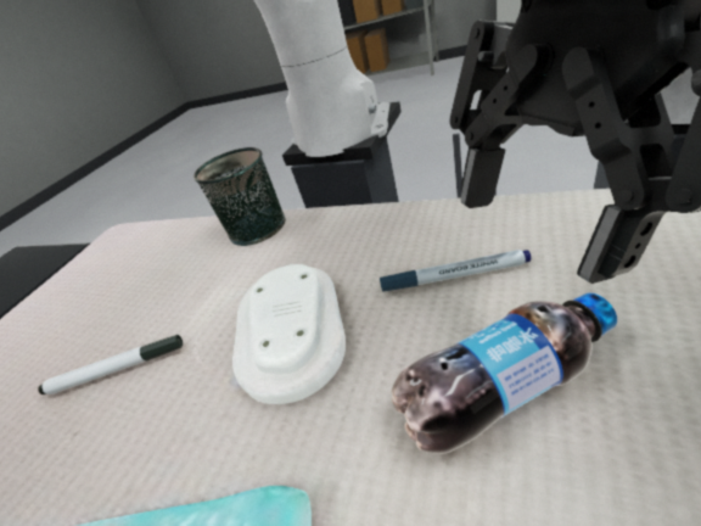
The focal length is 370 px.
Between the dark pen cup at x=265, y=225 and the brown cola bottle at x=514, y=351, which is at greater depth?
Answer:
dark pen cup
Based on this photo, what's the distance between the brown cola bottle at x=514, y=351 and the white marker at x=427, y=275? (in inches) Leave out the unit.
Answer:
5.3
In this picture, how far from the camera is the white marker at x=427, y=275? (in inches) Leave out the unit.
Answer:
13.7
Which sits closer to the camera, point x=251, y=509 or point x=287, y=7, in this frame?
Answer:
point x=251, y=509
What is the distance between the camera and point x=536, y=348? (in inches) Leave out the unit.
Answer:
8.8
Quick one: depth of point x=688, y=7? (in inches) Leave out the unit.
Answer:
5.0
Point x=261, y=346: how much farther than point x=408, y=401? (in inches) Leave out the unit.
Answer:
3.5
